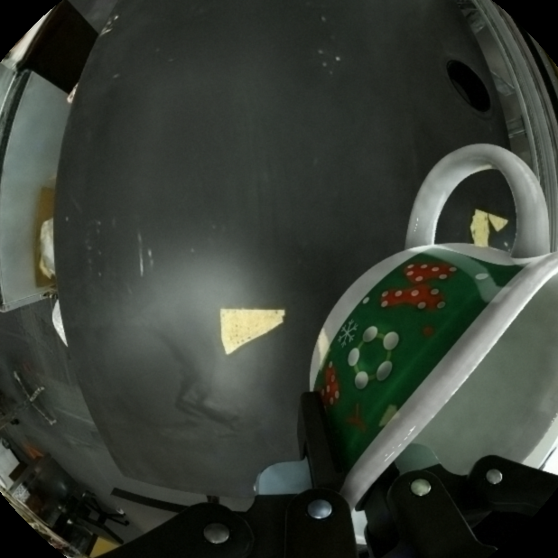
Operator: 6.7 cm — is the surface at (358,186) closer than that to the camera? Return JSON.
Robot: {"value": false}
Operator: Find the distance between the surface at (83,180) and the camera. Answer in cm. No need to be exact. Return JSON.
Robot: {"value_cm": 15}
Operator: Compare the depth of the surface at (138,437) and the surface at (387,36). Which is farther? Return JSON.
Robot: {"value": "surface at (138,437)"}
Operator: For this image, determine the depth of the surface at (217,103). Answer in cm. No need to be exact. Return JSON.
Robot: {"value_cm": 15}
